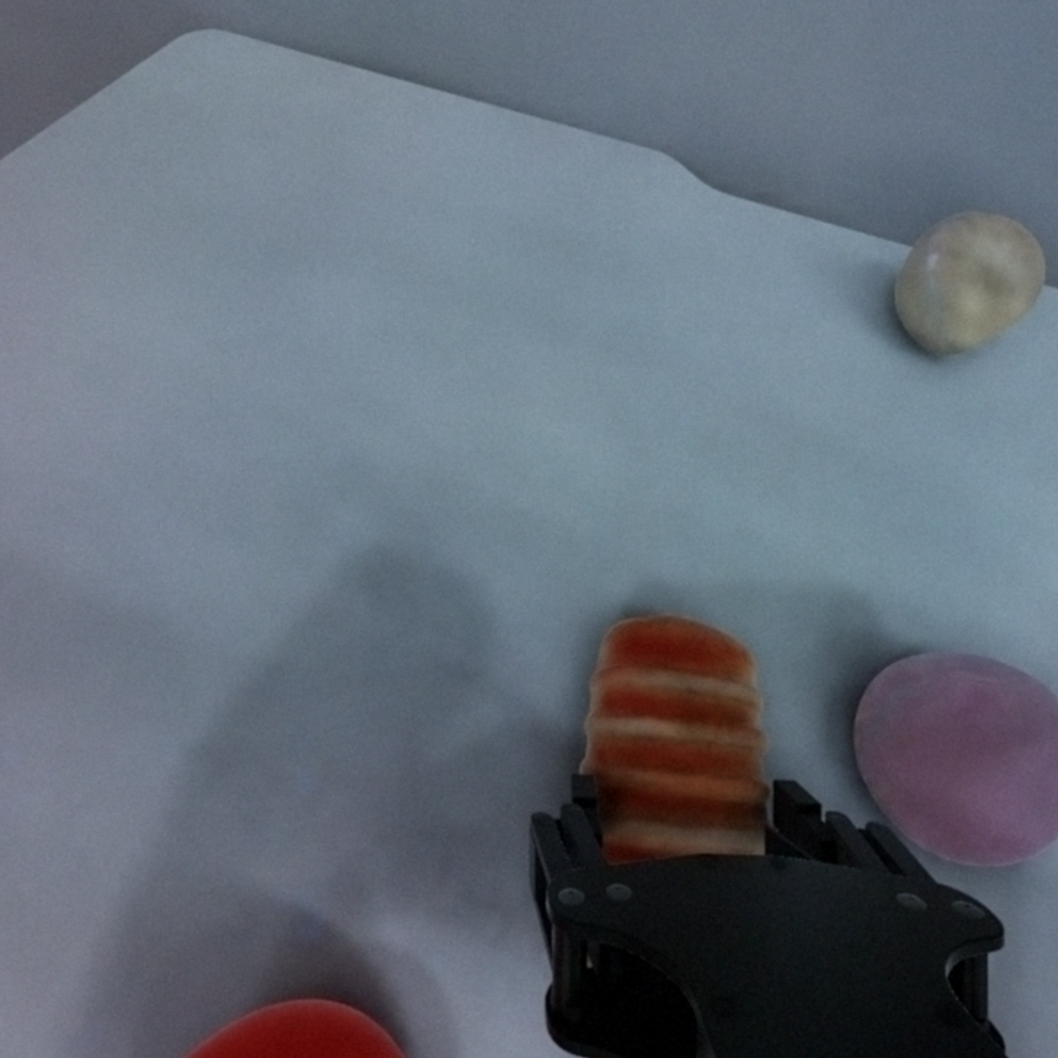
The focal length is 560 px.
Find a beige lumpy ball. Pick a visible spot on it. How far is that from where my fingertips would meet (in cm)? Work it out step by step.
Where the fingertips would meet: at (683, 809), depth ≈ 18.2 cm
Beige lumpy ball: at (997, 269), depth ≈ 26.4 cm
Forward = object depth − fingertip depth = 26.4 − 18.2 = 8.2 cm
Right of the fingertips ≈ 16.9 cm
Down from the fingertips ≈ -21.1 cm
Total distance = √(forward² + right² + down²) = √(8.2² + 16.9² + (-21.1)²) = 28.2 cm
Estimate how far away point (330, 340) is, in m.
0.31
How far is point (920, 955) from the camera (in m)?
0.10
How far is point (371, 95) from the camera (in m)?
0.41
